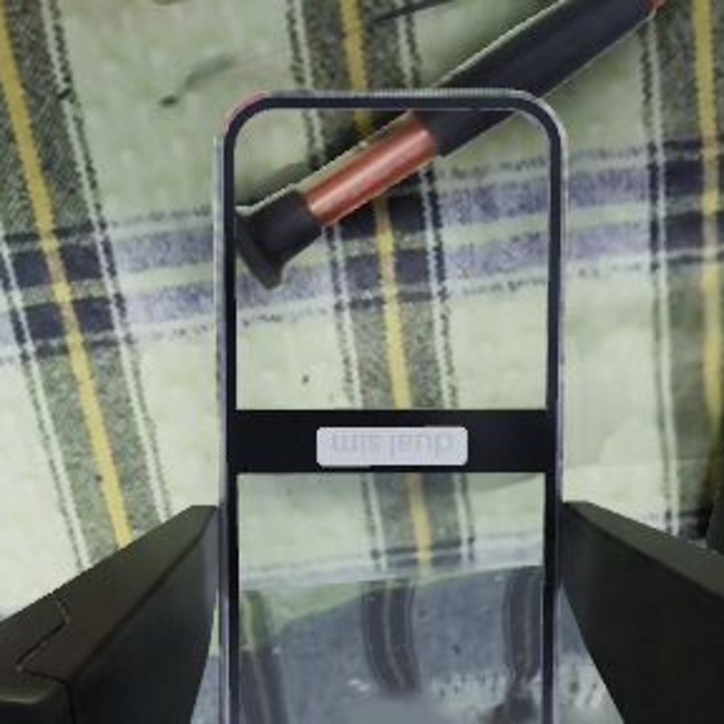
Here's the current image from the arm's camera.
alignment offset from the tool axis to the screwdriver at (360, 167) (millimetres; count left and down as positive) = (+1, -56)
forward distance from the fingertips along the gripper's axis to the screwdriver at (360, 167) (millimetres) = 42
